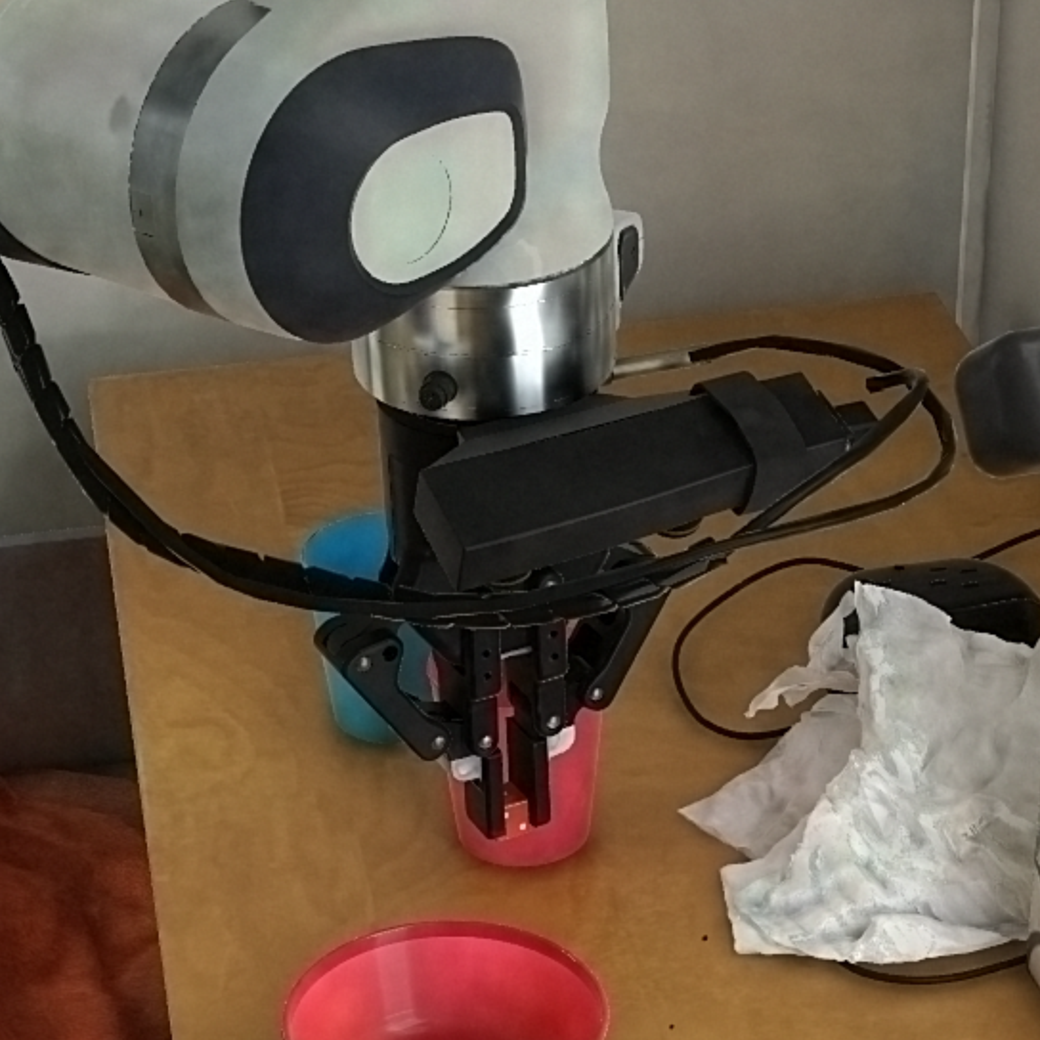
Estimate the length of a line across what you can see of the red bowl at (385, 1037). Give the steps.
Physical size ≈ 12.1 cm
Edges: (282, 1021), (607, 1021)
Size in the image = 607 − 282 = 325 px
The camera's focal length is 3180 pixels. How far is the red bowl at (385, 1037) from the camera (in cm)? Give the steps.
Depth = focal length × physical size / size in the image = 3180 × 12.1 / 325 = 118.4 cm
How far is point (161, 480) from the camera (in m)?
1.659
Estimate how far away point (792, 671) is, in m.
1.320
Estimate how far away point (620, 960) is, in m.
1.285
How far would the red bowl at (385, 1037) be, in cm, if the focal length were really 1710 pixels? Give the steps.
Depth = focal length × physical size / size in the image = 1710 × 12.1 / 325 = 63.7 cm
